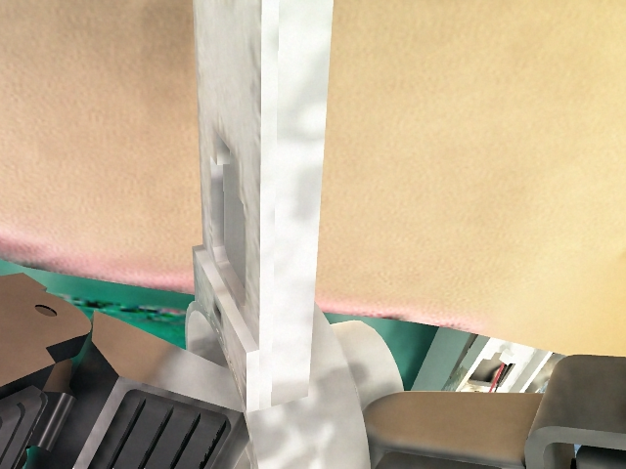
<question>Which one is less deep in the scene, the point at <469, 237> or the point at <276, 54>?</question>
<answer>the point at <276, 54></answer>
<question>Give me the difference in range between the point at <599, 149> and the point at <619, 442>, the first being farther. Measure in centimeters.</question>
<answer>about 7.7 cm</answer>
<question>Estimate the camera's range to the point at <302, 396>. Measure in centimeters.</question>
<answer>about 8.8 cm</answer>
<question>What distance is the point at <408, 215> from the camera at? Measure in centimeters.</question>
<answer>about 16.4 cm</answer>
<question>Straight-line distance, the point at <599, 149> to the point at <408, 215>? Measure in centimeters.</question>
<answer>about 4.3 cm</answer>
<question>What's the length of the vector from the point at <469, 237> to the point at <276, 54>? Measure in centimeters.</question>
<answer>about 11.5 cm</answer>
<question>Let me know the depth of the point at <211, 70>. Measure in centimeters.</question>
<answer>about 7.7 cm</answer>
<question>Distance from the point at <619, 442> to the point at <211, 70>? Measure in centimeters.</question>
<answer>about 5.9 cm</answer>
